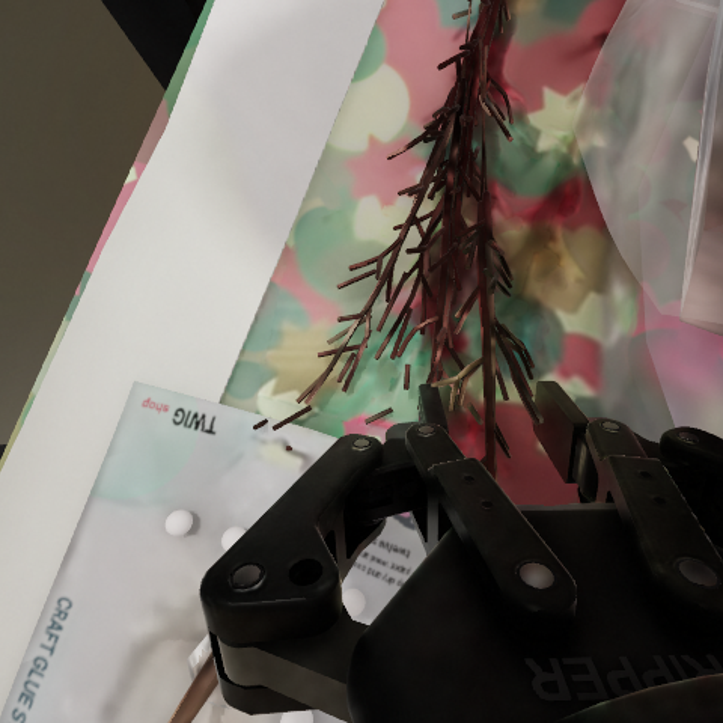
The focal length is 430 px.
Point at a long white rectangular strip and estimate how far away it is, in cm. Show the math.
Position in the image: (238, 101)
Endpoints: (69, 324), (222, 396)
Apparent size = √((222 - 69)² + (396 - 324)²) = 169 px
Physical size ≈ 7.6 cm
Distance = focal length · physical size / apparent size = 430 · 7.6 / 169 = 19.3 cm
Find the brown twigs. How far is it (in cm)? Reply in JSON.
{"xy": [491, 12], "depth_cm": 20.0}
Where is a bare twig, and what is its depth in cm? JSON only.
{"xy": [487, 312], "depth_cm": 16.9}
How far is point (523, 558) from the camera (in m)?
0.070
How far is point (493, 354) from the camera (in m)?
0.167
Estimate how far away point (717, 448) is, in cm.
10.9
